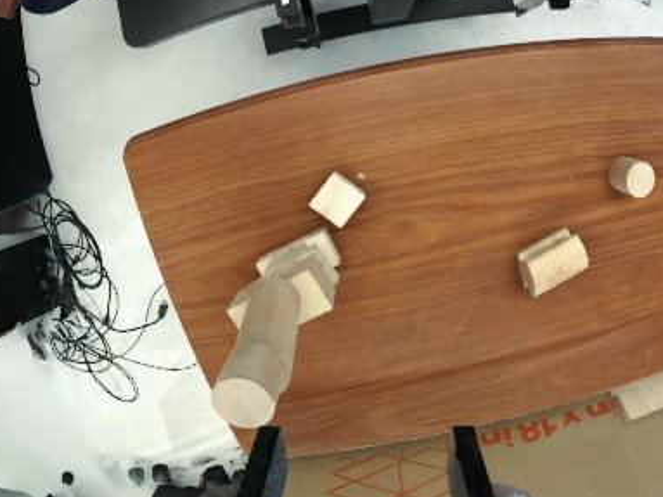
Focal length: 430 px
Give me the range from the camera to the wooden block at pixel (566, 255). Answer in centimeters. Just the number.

30.8

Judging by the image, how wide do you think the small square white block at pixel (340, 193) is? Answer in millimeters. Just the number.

29

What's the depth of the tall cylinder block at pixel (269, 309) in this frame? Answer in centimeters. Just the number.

22.1

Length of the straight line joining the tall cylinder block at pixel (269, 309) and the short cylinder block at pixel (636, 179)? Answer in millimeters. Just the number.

280

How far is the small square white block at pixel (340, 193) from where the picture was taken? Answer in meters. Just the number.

0.303

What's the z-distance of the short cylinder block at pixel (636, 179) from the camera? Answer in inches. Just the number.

11.3

